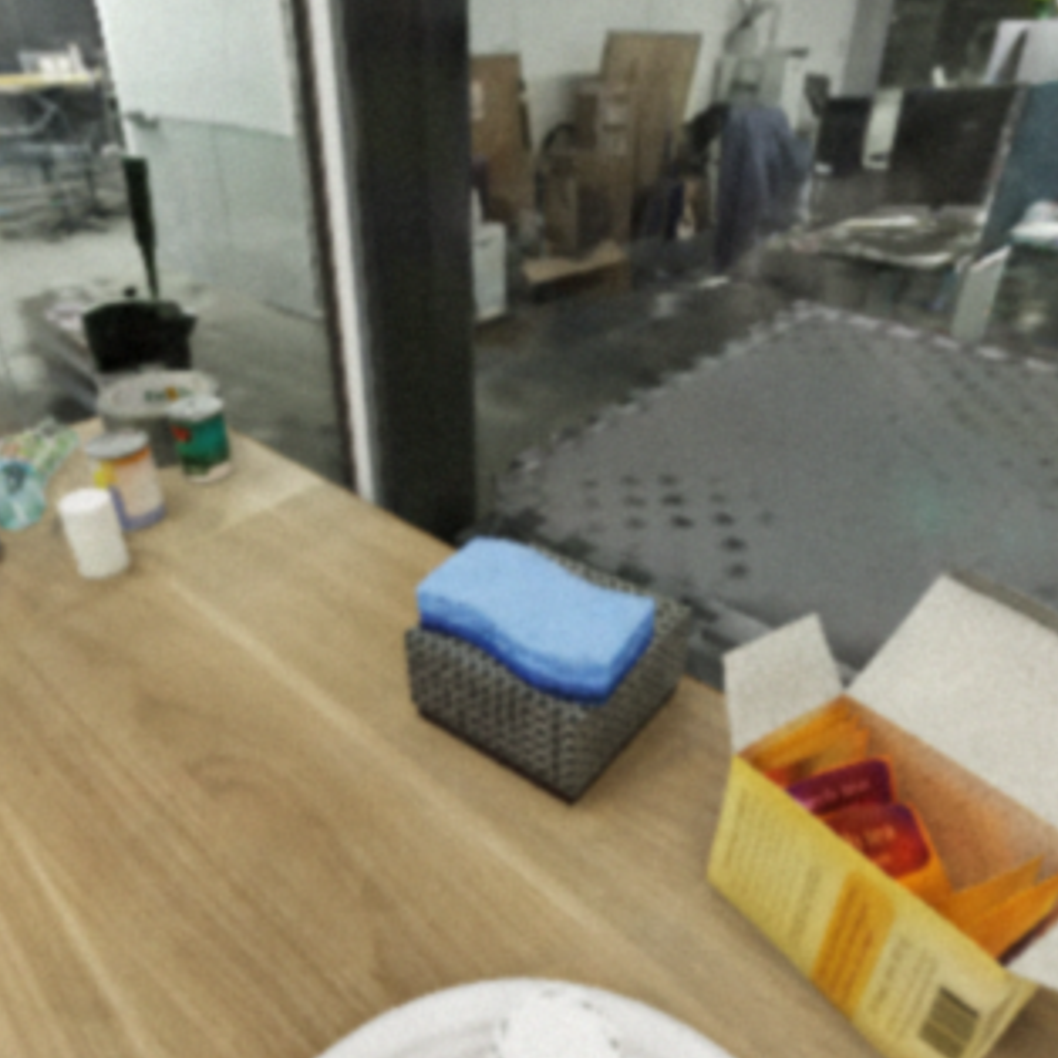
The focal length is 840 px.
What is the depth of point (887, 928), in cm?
29.3
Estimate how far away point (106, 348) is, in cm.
80.4
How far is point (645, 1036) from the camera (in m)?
0.30
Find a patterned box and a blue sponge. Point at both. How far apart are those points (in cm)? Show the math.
Patterned box: pixel (436, 678), depth ≈ 43.7 cm
Blue sponge: pixel (473, 587), depth ≈ 42.6 cm
Offset in the image plane ≈ 5.1 cm
Depth offset = 43.7 − 42.6 = 1.1 cm
Straight-line distance = √(offset in the image plane² + depth offset²) = √(5.1² + 1.1²) = 5.2 cm
